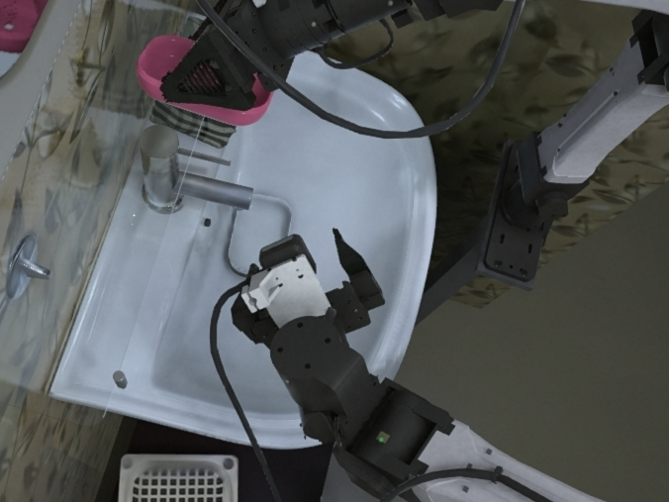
Q1. Which is farther out, point (333,306) or point (443,491)?
a) point (443,491)
b) point (333,306)
A1. b

Q2. depth from camera for point (556,273)
a) 89.2 cm
b) 61.4 cm
c) 188.3 cm
d) 129.6 cm
A2. c

Q3. Find the distance between point (392,75) and the camera.
a) 105.9 cm
b) 248.2 cm
c) 162.1 cm
A3. a

